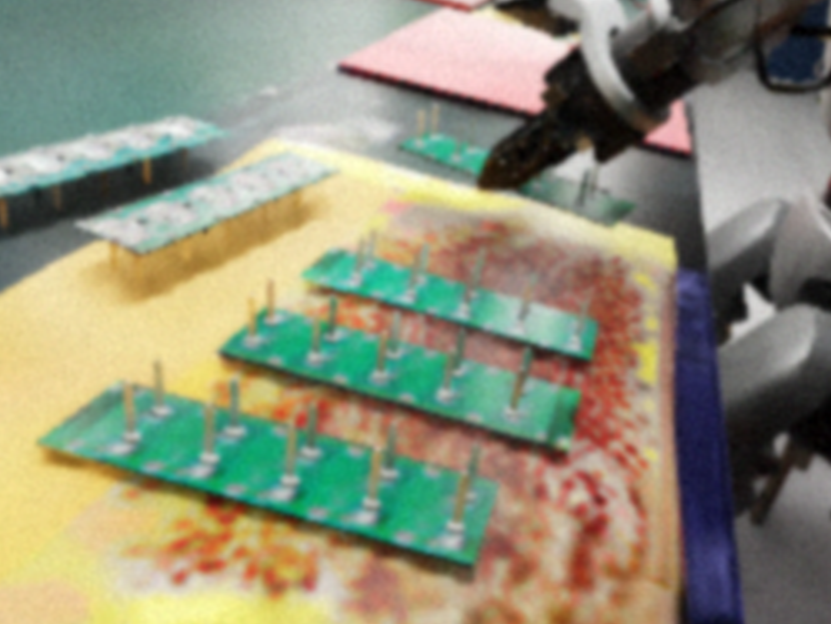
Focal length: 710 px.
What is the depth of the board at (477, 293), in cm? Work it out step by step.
Actual span ≈ 15.5 cm
Endpoints: (327, 250), (596, 327)
Apparent span = √((596 - 327)² + (327 - 250)²) = 280 px
Depth = focal length · actual span / apparent span = 710 · 15.5 / 280 = 39.3 cm
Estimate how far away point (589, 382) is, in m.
0.346
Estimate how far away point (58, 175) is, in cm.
37.6
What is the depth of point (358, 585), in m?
0.216
